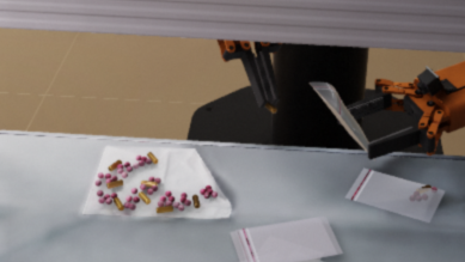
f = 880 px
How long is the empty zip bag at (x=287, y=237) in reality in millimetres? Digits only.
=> 106
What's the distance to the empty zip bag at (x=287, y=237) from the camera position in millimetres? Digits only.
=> 1006
